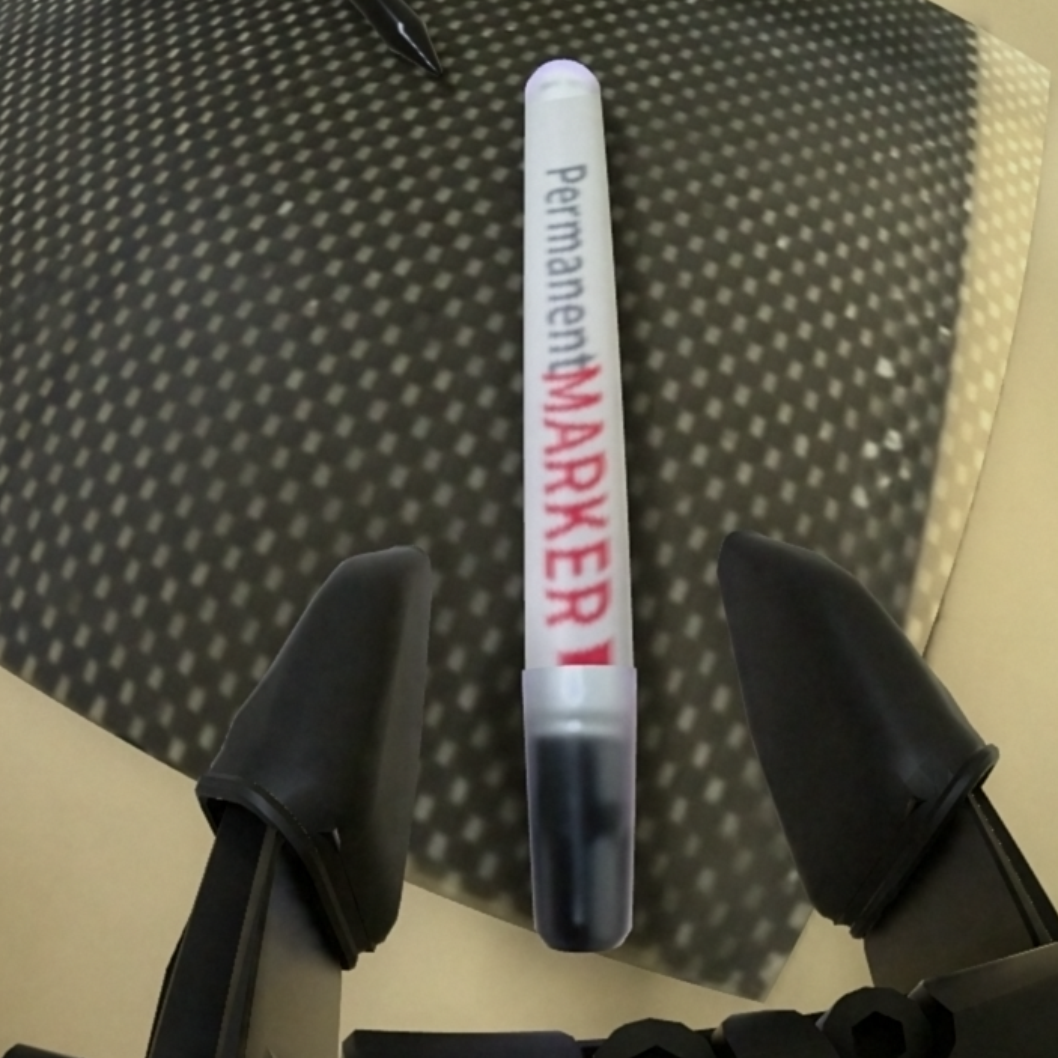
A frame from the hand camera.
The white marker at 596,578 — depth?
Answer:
The camera is 105 mm from the white marker at 596,578.
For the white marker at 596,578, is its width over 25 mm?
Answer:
no
